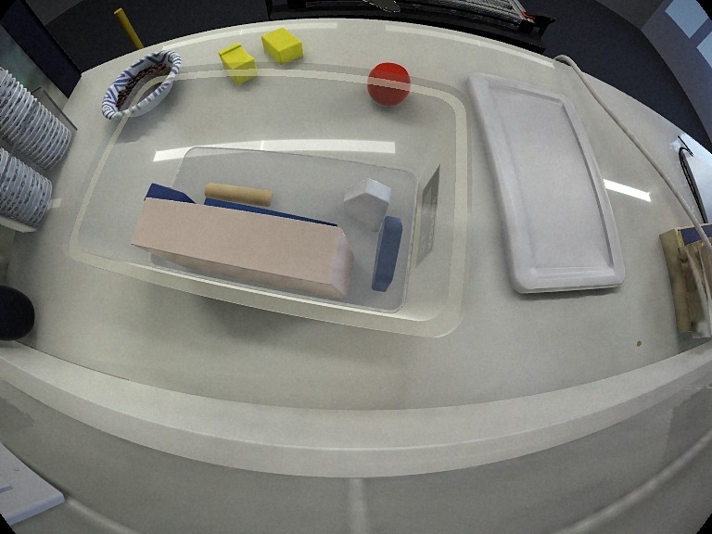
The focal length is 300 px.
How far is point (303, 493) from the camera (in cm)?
13.4
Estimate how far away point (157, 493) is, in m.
0.101
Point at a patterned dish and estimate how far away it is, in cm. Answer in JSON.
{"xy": [175, 58], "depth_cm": 31.9}
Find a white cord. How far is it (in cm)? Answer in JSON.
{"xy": [633, 139], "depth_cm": 28.2}
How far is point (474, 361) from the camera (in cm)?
27.9
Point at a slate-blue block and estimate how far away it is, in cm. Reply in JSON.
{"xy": [387, 230], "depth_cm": 23.9}
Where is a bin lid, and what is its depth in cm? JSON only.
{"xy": [580, 254], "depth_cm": 30.2}
